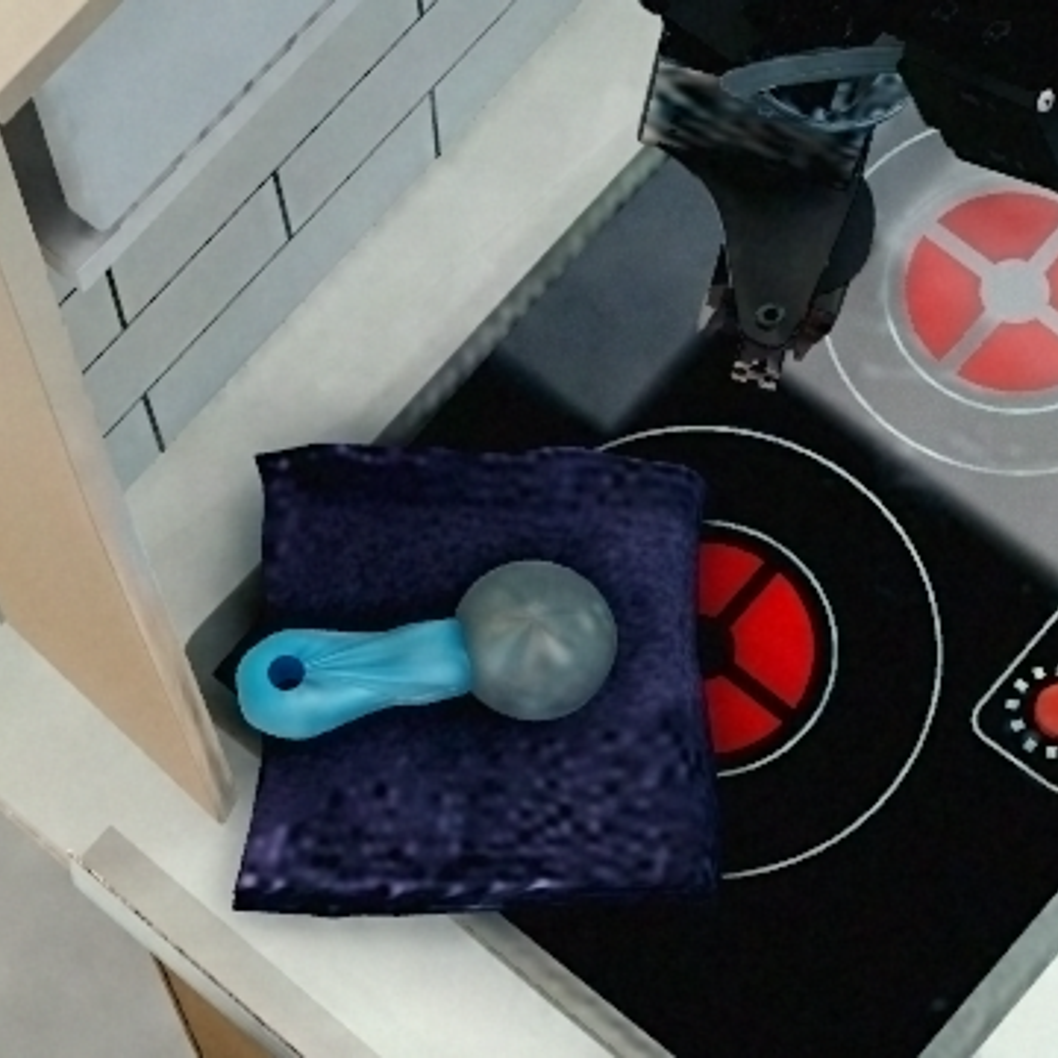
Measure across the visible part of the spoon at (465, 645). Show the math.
Real span ≈ 8.4 cm
Edge pixels: (238, 664), (616, 633)
Span in pixels = √((616 − 238)² + (664 − 633)²) = 379 px
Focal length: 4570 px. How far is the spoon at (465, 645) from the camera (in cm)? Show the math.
Depth = focal length × real span ÷ span in pixels = 4570 × 8.4 ÷ 379 = 101.3 cm
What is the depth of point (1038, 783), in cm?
102.3
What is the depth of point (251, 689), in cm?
100.7
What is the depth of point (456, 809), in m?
1.01
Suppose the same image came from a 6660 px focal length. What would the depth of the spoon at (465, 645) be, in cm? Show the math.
Depth = focal length × real span ÷ span in pixels = 6660 × 8.4 ÷ 379 = 147.6 cm
